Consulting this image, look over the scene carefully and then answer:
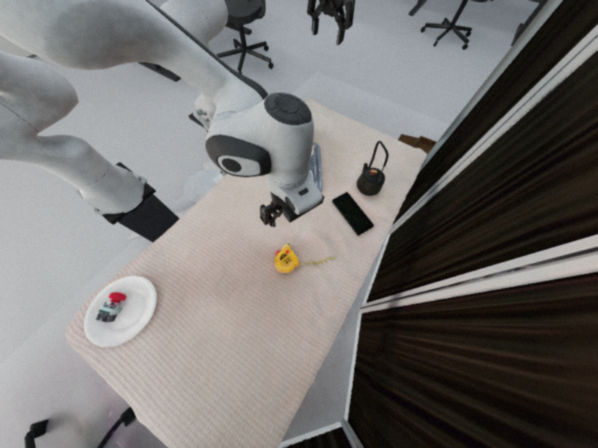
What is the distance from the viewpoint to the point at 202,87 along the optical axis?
35.6cm

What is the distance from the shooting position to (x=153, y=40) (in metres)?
0.275

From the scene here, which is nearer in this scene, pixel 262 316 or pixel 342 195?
pixel 262 316

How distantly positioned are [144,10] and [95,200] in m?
0.613

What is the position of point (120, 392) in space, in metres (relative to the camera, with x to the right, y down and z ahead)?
(-0.433, 0.409, 0.504)

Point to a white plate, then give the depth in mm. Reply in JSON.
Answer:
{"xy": [143, 301], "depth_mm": 589}

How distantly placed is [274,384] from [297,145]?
1.845 feet

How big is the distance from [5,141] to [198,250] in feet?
1.449

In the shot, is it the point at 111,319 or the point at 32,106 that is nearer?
the point at 32,106

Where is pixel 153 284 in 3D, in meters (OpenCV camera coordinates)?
(-0.431, 0.178, 0.614)

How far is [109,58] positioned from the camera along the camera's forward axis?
24.7cm

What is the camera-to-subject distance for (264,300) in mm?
603

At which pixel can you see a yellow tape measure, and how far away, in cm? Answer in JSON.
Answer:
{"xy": [283, 258], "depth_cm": 62.7}

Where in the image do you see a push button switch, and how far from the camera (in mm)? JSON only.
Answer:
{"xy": [113, 308], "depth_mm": 552}

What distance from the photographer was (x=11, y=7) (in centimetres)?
18.0

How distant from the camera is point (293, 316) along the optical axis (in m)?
0.586

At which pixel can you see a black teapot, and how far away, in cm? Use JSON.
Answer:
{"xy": [364, 188], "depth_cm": 74.5}

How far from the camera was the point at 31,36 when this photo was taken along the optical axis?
7.80 inches

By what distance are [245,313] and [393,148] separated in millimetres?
843

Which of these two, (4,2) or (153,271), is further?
(153,271)

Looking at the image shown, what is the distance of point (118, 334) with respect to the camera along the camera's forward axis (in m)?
0.546

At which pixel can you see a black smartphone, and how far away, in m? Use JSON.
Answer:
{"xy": [346, 206], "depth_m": 0.737}
